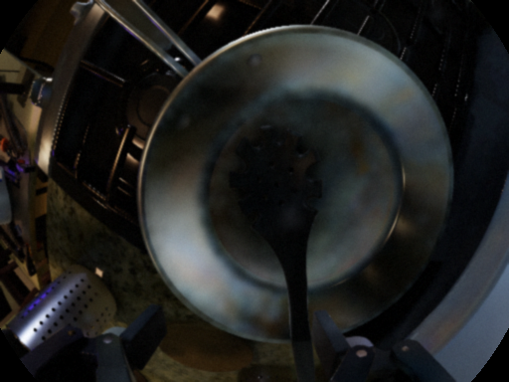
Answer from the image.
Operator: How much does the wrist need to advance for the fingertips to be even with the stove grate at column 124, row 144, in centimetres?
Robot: 4.9 centimetres
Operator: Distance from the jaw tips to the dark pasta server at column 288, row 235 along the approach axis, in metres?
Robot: 0.031 metres
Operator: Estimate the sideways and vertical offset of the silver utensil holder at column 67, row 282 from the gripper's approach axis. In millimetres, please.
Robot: left: 270 millimetres and down: 54 millimetres
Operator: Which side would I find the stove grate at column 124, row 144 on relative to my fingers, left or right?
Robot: left
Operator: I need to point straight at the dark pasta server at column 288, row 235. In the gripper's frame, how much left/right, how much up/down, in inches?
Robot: right: 1.4 inches and up: 1.9 inches
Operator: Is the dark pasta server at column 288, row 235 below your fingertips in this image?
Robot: no
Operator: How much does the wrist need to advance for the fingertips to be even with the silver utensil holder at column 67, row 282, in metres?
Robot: 0.077 metres
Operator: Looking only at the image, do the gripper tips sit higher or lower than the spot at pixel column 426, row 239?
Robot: lower
